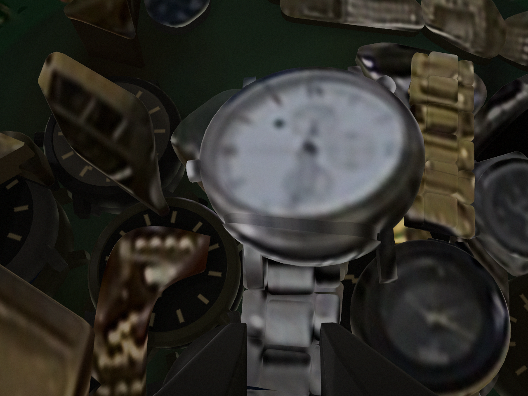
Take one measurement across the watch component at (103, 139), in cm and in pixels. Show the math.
Real size ~ 2.0 cm
Endpoints: (87, 163), (135, 96)
Size in pixels = sqrt((135 - 87)**2 + (163 - 96)**2) = 82 px
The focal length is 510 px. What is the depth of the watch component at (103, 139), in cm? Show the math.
Distance = focal length * real size / size in pixels = 510 * 2.0 / 82 = 12.4 cm
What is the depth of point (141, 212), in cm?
11.8
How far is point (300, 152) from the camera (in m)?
0.09
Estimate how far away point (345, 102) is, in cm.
9.4
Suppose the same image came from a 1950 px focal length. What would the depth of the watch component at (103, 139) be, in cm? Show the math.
Distance = focal length * real size / size in pixels = 1950 * 2.0 / 82 = 47.6 cm
